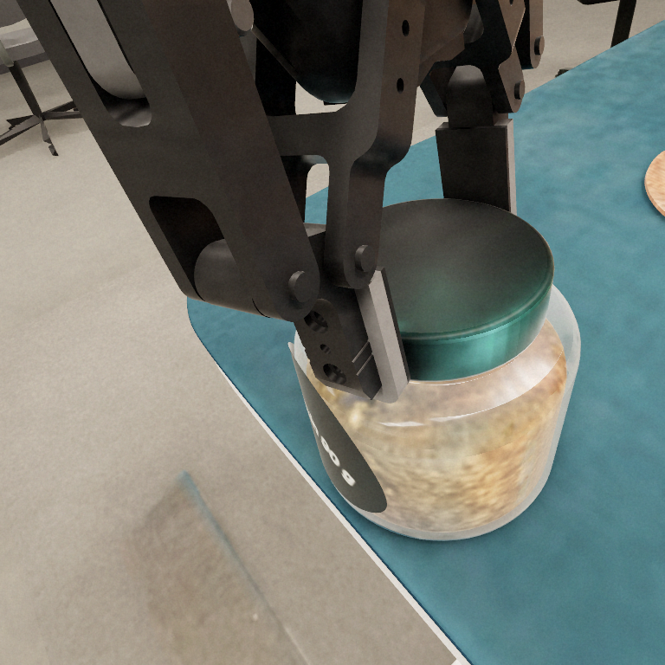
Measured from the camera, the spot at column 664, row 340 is 22.8 centimetres away.
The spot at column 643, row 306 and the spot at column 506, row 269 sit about 14.8 centimetres from each other.
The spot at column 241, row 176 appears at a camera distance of 7.0 centimetres.
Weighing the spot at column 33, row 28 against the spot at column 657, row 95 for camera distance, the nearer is the spot at column 33, row 28.
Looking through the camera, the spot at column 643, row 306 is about 24.5 centimetres away.
